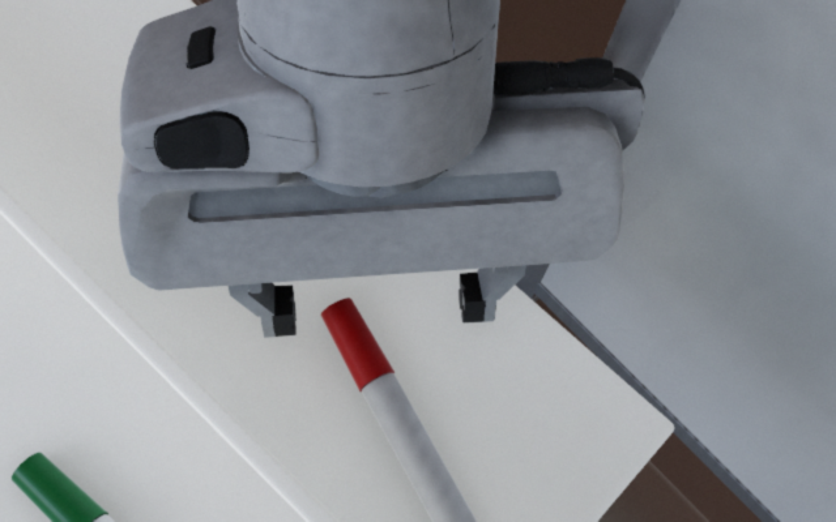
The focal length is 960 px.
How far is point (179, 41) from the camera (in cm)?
33.8
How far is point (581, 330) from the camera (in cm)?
100.8
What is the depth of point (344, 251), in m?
0.384
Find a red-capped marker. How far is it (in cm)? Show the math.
Pixel: (419, 471)
Edges: (401, 464), (434, 445)
Size in pixels = √((434 - 401)² + (464 - 445)²) = 38 px
True size ≈ 1.8 cm
Depth = focal length · true size / size in pixels = 960 · 1.8 / 38 = 45.5 cm
